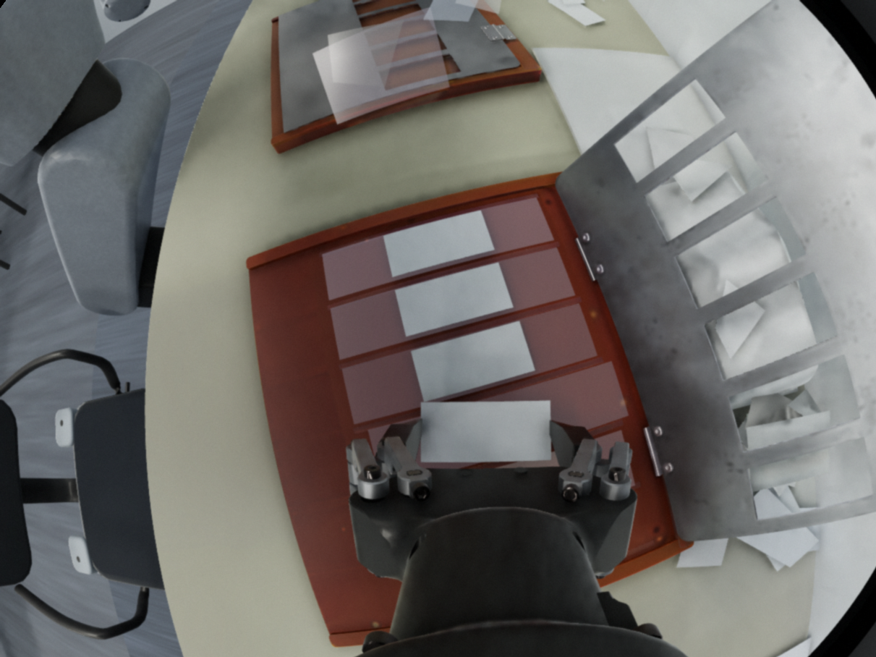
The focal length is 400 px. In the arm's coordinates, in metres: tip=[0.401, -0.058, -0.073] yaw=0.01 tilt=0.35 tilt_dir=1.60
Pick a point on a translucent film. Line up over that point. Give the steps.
Translucent film: pixel (370, 320)
Going straight down, the gripper lands at: (485, 424)
Offset right in the picture ≈ -0.081 m
Offset up in the picture ≈ 0.069 m
Picture right, in the arm's axes = (cos(yaw), sin(yaw)) = (cos(0.01), sin(0.01)) = (1.000, 0.010)
Picture up, in the arm's axes = (-sin(yaw), cos(yaw)) = (-0.010, 1.000)
Move = offset right · picture right + offset up · picture up = -0.081 · (1.000, 0.010) + 0.069 · (-0.010, 1.000) = (-0.082, 0.068) m
Target = tip + move = (0.401, -0.058) + (-0.082, 0.068) = (0.319, 0.010) m
Distance to move = √((-0.082)² + 0.068²) = 0.107 m
Already lined up (within 0.02 m)? 0.107 ≥ 0.02, so no
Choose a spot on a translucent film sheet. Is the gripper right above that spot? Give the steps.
Translucent film sheet: pixel (355, 90)
Going straight down, the gripper lands at: (485, 424)
Offset right in the picture ≈ -0.126 m
Offset up in the picture ≈ 0.305 m
Picture right, in the arm's axes = (cos(yaw), sin(yaw)) = (cos(0.01), sin(0.01)) = (1.000, 0.010)
Picture up, in the arm's axes = (-sin(yaw), cos(yaw)) = (-0.010, 1.000)
Move = offset right · picture right + offset up · picture up = -0.126 · (1.000, 0.010) + 0.305 · (-0.010, 1.000) = (-0.129, 0.304) m
Target = tip + move = (0.401, -0.058) + (-0.129, 0.304) = (0.272, 0.246) m
Distance to move = √((-0.129)² + 0.304²) = 0.330 m
Lined up (within 0.02 m)? 0.330 ≥ 0.02, so no
